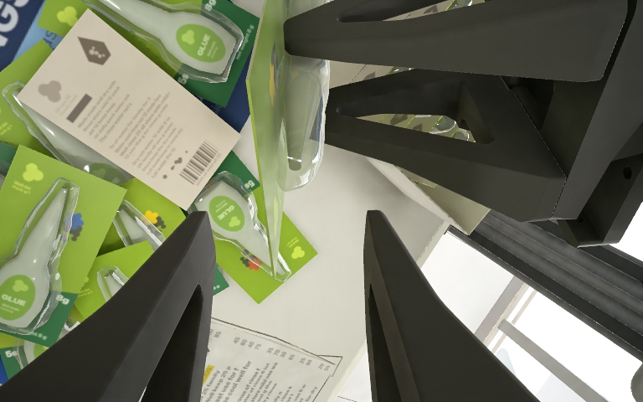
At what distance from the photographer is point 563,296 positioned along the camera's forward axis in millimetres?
682

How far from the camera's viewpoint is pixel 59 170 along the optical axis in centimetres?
29.9

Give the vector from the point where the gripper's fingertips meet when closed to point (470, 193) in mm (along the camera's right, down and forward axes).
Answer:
(51, -8, 42)

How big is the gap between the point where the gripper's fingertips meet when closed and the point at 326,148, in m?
0.28

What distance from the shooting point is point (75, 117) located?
29.4 centimetres

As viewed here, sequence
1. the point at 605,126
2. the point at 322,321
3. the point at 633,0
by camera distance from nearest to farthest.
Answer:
the point at 633,0 → the point at 605,126 → the point at 322,321

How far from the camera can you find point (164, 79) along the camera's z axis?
31.4 cm

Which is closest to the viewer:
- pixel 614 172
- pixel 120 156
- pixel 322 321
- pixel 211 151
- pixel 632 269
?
pixel 614 172

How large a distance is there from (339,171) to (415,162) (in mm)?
246

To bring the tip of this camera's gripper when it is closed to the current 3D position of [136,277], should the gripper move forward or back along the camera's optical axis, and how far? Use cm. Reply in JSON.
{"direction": "back", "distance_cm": 3.0}

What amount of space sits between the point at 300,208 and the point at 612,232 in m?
0.26

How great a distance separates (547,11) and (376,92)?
64 mm

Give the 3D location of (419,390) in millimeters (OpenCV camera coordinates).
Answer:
(11, 22, 61)

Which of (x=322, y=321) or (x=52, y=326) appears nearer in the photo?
(x=52, y=326)

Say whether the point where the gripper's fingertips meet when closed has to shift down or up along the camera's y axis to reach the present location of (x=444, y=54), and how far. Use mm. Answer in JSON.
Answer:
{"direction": "up", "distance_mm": 42}

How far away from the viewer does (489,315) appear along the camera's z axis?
1775 mm

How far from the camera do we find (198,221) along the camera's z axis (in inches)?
4.05

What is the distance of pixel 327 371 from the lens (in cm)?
46.5

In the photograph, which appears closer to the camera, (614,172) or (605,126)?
(605,126)

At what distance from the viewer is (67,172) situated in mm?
300

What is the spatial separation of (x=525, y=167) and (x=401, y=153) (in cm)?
3.4

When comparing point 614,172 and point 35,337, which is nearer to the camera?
point 614,172

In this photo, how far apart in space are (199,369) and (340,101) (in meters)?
0.10

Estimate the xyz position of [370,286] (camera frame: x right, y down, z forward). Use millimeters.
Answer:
(10, 17, 103)

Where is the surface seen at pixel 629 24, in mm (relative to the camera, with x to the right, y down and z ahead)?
(66, -38, 114)

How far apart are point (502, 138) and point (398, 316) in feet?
0.32

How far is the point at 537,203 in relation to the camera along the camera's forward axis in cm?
15.1
